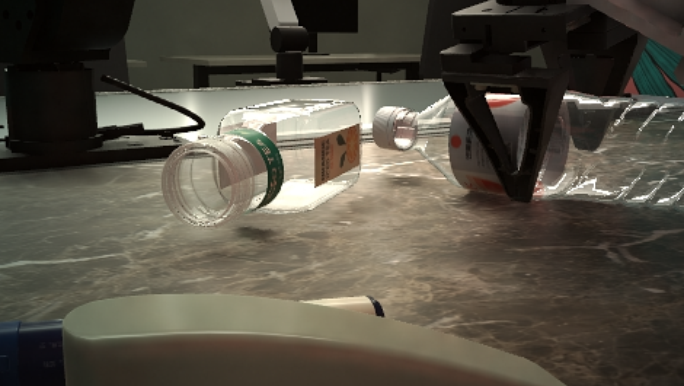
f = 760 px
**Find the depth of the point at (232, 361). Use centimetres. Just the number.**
12.5

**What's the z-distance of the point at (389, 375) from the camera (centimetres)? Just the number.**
13.5

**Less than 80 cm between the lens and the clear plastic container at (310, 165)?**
yep

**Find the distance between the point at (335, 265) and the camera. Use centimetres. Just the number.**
32.1

